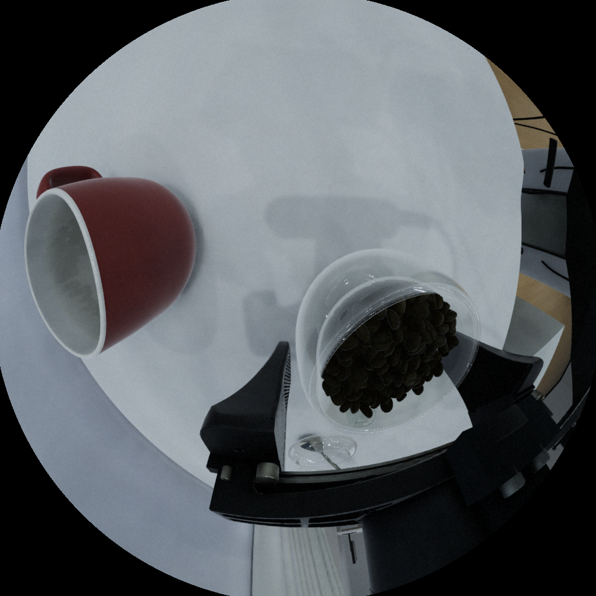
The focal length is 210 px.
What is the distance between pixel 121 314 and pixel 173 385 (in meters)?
0.16

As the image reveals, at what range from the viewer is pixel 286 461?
0.828 feet

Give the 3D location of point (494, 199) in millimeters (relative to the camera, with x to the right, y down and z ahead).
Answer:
(184, -92, 120)

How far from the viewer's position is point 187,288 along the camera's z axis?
0.14 meters

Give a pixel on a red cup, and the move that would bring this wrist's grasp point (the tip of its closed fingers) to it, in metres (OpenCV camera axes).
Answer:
(124,260), offset (-0.113, -0.044, -0.062)

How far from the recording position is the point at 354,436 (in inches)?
9.00

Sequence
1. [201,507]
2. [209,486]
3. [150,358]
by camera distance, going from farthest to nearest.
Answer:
1. [209,486]
2. [201,507]
3. [150,358]

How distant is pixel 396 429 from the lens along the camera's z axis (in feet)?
0.76

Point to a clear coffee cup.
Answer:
(353,299)

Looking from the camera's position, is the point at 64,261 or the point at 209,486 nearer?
the point at 64,261

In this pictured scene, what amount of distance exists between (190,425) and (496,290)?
397mm

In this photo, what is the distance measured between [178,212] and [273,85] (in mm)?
109

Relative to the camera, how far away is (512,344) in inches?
19.66

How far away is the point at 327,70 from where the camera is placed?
8.5cm

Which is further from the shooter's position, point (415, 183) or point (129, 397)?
point (129, 397)

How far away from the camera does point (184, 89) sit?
3.33 inches

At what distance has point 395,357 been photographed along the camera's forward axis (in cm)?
9.0

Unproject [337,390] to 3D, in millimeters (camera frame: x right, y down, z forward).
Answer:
(20, 46, 97)

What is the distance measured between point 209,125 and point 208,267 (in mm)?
104
